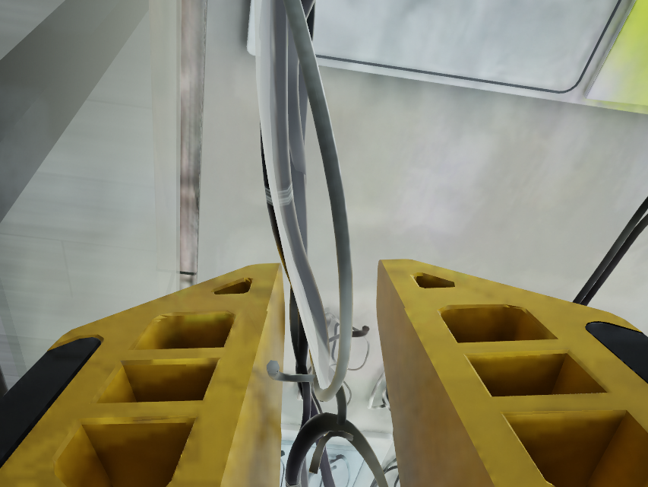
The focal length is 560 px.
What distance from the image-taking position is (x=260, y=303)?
76mm

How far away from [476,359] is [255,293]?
33mm

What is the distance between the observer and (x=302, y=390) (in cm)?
11.2

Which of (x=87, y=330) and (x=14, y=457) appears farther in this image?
(x=87, y=330)

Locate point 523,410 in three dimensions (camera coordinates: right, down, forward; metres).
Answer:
(0.018, 0.015, 0.052)

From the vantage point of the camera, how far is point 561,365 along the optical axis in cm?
6.3

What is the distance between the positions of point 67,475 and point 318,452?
0.142 ft

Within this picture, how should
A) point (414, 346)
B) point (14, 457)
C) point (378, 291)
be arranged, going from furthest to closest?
point (378, 291)
point (414, 346)
point (14, 457)

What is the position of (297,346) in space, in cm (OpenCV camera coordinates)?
(-0.5, 1.9, 10.4)

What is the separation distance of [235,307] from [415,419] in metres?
0.028

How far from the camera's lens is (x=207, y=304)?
76 millimetres

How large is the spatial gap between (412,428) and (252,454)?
0.079ft

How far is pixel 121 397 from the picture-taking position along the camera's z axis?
0.061 metres

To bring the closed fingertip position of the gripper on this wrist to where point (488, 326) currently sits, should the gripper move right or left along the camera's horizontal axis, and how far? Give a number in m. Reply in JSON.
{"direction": "right", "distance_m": 0.022}

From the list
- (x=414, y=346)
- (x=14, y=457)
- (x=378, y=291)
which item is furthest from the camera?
(x=378, y=291)

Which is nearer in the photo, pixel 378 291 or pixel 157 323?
pixel 157 323

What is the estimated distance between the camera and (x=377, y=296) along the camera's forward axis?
0.322ft

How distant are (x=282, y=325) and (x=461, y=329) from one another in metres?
0.033

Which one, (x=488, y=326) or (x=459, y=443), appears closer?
(x=459, y=443)

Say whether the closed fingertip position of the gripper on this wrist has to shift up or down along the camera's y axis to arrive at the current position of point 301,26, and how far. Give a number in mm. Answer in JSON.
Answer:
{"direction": "up", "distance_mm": 19}

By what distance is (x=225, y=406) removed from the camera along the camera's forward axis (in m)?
0.053

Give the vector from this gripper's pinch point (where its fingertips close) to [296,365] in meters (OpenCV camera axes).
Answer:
(-0.006, 0.017, 0.011)

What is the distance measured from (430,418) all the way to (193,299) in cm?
3.6

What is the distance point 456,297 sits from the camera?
0.251 feet

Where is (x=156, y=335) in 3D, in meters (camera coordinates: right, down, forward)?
(-0.022, 0.012, 0.073)

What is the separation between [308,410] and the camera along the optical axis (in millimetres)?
114

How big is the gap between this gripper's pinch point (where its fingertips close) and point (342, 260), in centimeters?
6.0
